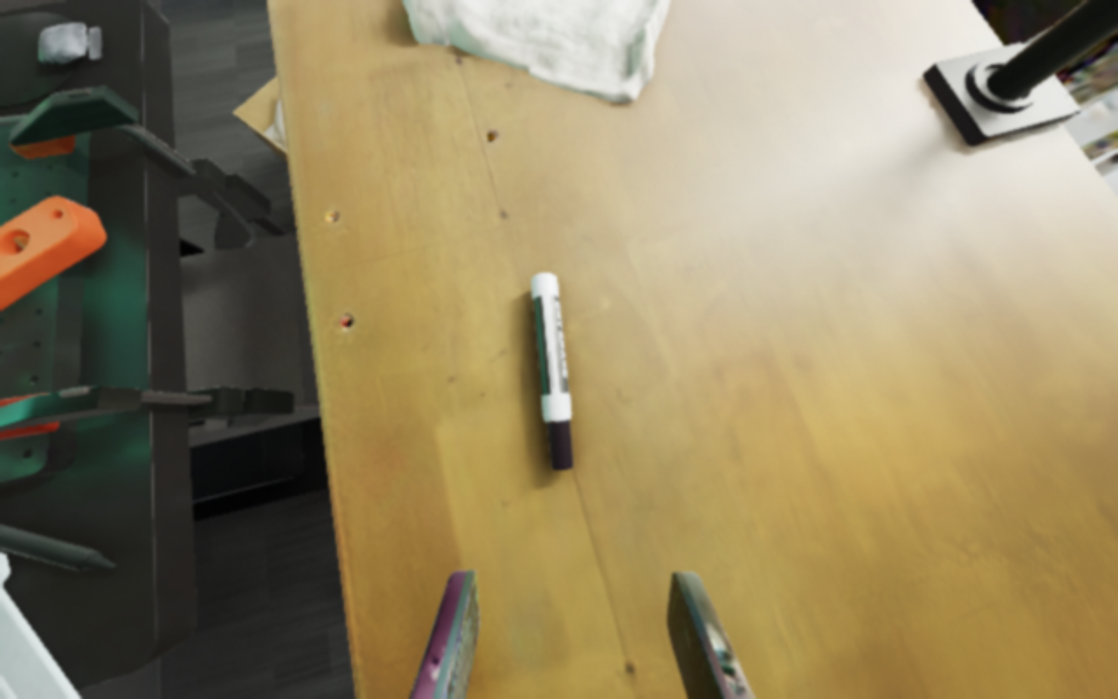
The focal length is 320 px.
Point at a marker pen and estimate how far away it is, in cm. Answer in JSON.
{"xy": [556, 366], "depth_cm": 19.2}
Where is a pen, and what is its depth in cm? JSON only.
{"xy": [16, 544], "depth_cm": 20.2}
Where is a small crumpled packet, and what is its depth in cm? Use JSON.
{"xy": [67, 44], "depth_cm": 29.0}
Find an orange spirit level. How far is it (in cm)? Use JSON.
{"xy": [23, 245], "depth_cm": 23.0}
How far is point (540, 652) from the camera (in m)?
0.175
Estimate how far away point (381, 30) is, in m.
0.268
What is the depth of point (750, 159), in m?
0.247
